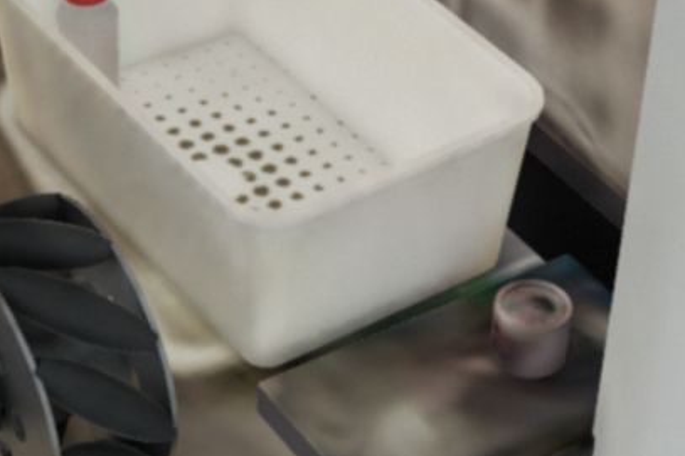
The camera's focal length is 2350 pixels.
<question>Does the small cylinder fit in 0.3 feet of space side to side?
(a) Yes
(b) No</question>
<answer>a</answer>
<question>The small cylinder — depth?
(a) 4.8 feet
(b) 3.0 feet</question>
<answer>a</answer>
